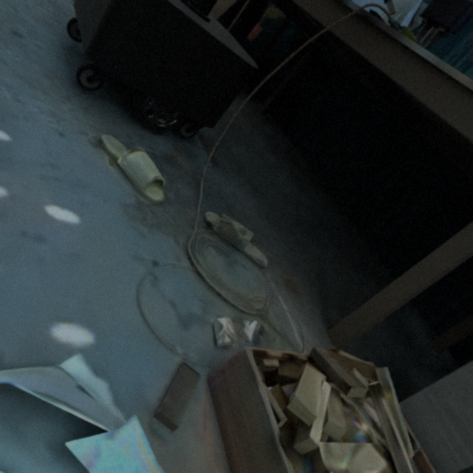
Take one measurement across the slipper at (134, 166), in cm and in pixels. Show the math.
Physical size: about 9.2 cm
Opposite edges: (124, 175), (148, 156)
Apparent size = sqrt((148 - 124)^2 + (175 - 156)^2) = 31 px
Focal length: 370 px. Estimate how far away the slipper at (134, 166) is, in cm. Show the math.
Distance = focal length * physical size / apparent size = 370 * 9.2 / 31 = 109.8 cm
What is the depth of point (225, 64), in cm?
130.2
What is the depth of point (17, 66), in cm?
112.1
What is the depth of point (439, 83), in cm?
98.4
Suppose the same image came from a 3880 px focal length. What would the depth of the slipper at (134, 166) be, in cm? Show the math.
Distance = focal length * physical size / apparent size = 3880 * 9.2 / 31 = 1151.5 cm
